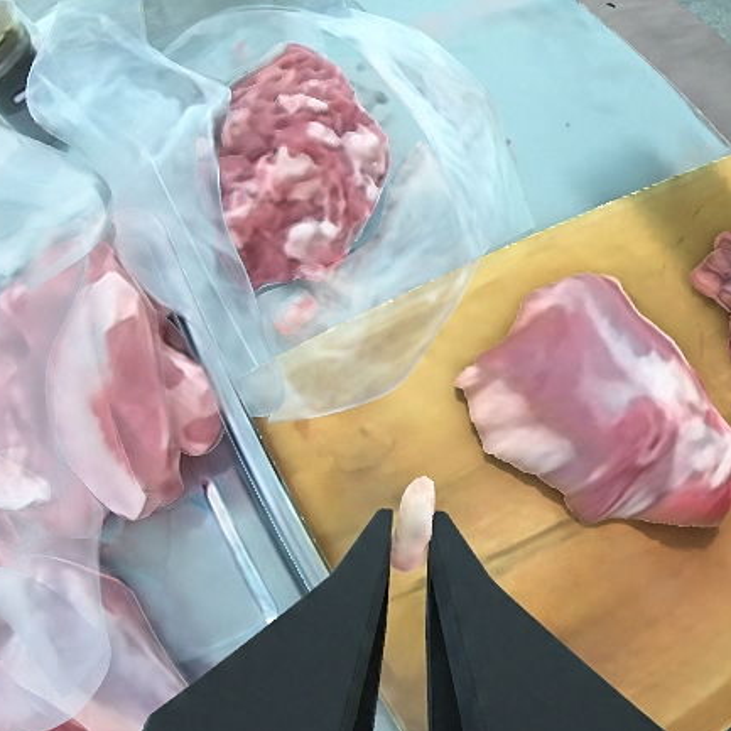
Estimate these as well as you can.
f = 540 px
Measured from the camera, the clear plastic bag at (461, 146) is 27.4 centimetres away.
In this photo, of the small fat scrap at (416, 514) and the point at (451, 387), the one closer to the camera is the small fat scrap at (416, 514).
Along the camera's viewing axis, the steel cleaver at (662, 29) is 24.6 centimetres out.
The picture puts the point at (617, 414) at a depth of 23.4 centimetres.
